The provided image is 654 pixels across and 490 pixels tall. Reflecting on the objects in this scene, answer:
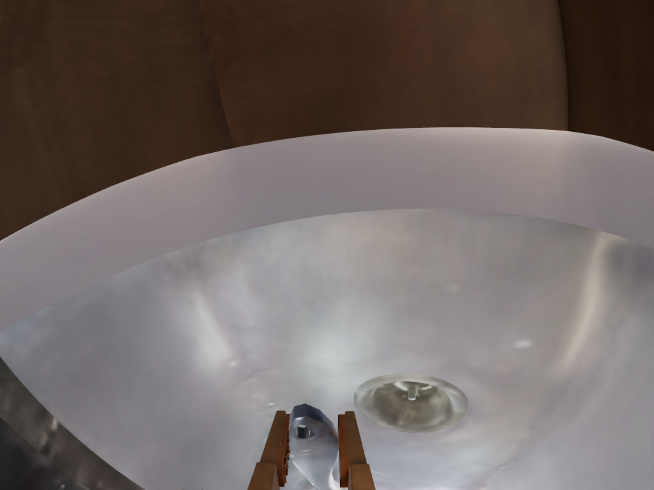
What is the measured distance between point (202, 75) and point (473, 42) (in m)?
0.34

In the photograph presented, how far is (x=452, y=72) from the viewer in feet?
0.98

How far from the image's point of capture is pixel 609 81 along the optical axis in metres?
0.17

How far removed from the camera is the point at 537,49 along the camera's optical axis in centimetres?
25.0

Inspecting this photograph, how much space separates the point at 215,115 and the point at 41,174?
25.6 cm

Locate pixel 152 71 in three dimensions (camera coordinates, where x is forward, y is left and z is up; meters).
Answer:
(0.276, 0.193, 0.193)

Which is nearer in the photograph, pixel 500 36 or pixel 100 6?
pixel 100 6

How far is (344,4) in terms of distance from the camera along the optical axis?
290 mm

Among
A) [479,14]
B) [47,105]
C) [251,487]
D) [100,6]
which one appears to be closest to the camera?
[251,487]

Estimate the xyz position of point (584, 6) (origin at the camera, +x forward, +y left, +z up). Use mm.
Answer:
(166, -245, 227)

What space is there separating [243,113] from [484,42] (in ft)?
1.04

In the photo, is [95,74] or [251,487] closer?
[251,487]

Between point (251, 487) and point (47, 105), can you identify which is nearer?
point (251, 487)

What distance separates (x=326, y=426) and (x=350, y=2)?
0.39m

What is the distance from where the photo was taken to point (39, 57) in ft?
0.49

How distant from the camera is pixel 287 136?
0.40m

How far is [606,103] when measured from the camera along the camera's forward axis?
187 millimetres

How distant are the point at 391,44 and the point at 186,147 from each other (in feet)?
0.88

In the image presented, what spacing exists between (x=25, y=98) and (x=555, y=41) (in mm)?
516

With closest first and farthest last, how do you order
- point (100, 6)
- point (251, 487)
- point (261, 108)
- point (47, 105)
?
point (251, 487) < point (47, 105) < point (100, 6) < point (261, 108)

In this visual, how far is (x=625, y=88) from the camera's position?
0.15 metres

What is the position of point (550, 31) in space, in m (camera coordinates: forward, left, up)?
(0.233, -0.251, 0.239)

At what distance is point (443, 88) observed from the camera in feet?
1.02
